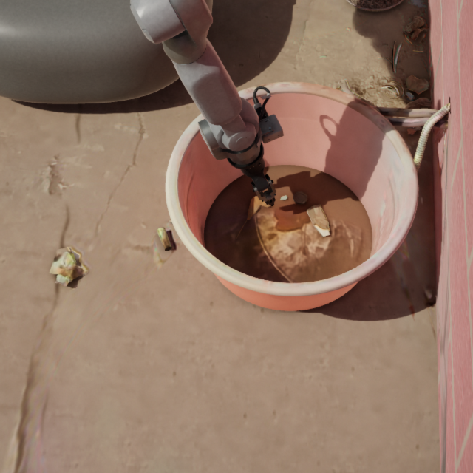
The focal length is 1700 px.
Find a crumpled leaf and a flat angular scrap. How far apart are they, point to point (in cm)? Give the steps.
Crumpled leaf: at (69, 270), depth ~ 328.5 cm
Flat angular scrap: at (318, 218), depth ~ 334.7 cm
Difference in the image plane ~ 49.6 cm
Depth difference = 334.7 - 328.5 = 6.2 cm
Straight-line distance = sqrt(difference in the image plane**2 + depth difference**2) = sqrt(49.6**2 + 6.2**2) = 50.0 cm
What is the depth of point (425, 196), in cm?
339.6
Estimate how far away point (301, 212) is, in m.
3.364
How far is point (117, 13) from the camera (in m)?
3.309
